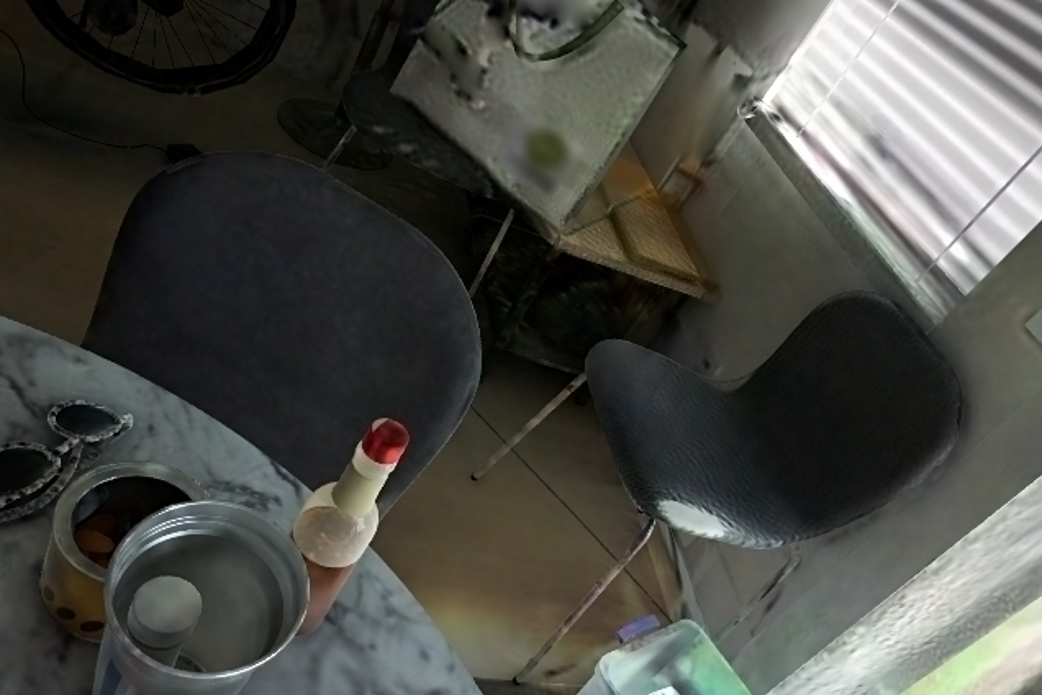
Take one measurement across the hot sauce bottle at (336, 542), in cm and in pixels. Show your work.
True size ≈ 4.4 cm
Edges: (296, 518), (360, 556)
Apparent size = sqrt((360 - 296)^2 + (556 - 518)^2) = 74 px
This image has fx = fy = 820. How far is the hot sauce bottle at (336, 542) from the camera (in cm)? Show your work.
Depth = focal length * true size / apparent size = 820 * 4.4 / 74 = 48.8 cm
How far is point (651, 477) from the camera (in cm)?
132.8
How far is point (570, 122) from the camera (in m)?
1.706
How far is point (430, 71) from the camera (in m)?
1.772
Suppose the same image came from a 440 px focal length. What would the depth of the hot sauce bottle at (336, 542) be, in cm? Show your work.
Depth = focal length * true size / apparent size = 440 * 4.4 / 74 = 26.2 cm
